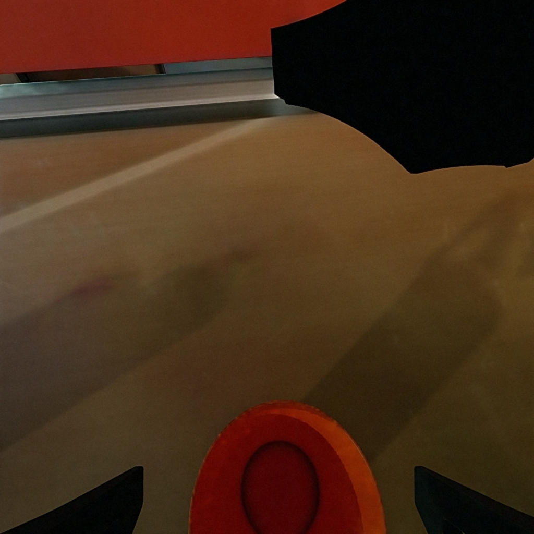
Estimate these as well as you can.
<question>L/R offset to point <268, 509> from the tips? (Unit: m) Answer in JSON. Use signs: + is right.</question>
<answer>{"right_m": -0.004}</answer>
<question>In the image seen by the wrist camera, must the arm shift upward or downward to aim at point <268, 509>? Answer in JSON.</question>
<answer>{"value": "down"}</answer>
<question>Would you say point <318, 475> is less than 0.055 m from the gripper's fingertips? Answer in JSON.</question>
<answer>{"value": false}</answer>
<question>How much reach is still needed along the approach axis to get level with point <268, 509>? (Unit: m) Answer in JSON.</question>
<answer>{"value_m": 0.068}</answer>
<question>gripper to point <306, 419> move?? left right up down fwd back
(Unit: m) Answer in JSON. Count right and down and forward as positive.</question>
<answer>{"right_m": 0.016, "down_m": -0.001, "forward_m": 0.039}</answer>
